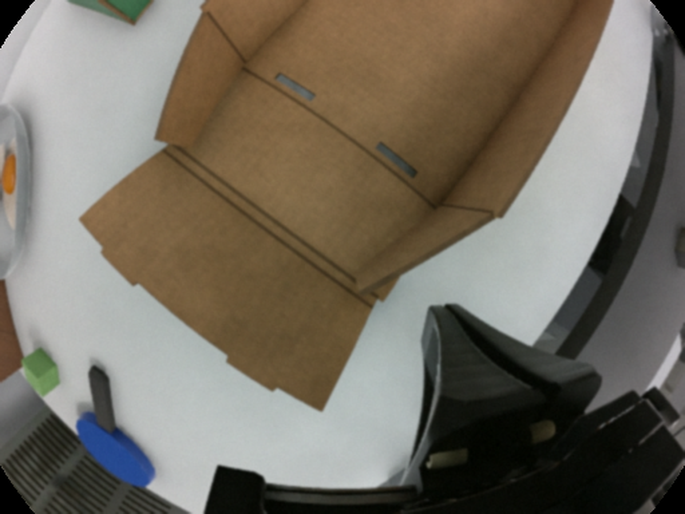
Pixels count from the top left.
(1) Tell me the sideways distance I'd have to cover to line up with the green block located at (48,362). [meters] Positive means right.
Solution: -0.360
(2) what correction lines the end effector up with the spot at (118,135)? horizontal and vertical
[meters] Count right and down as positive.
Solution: -0.190, -0.096
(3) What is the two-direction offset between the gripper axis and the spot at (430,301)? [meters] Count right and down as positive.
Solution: +0.007, +0.012
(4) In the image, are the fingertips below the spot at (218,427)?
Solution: no
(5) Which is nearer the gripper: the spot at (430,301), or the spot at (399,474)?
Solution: spot at (430,301)
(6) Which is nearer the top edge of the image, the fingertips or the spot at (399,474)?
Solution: the fingertips
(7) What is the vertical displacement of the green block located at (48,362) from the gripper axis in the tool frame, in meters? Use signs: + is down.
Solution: +0.095
